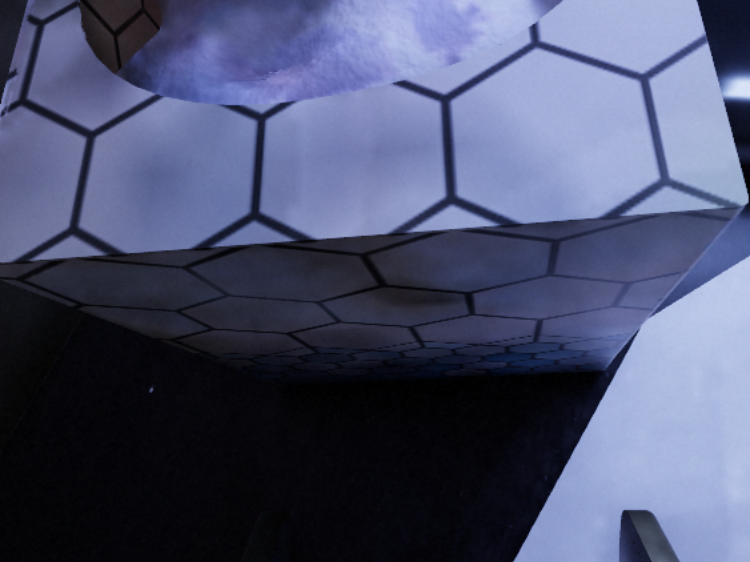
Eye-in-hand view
Query: What about point x=562, y=364, within 2 centimetres of the jaw tips?
Result: no
